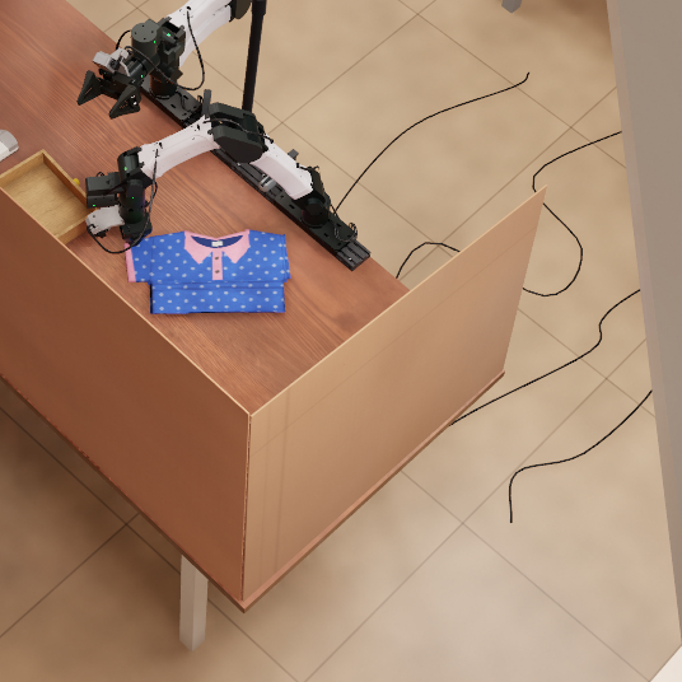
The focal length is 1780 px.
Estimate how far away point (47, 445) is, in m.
4.546
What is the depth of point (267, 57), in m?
5.278
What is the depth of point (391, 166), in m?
5.101
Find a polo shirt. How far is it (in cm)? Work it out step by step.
Location: (246, 271)
Edge pixels: (127, 272), (289, 270)
Apparent size = √((289 - 127)² + (272 - 270)²) = 162 px
Real size ≈ 36.2 cm
Distance = focal length × real size / apparent size = 1780 × 36.2 / 162 = 397.8 cm
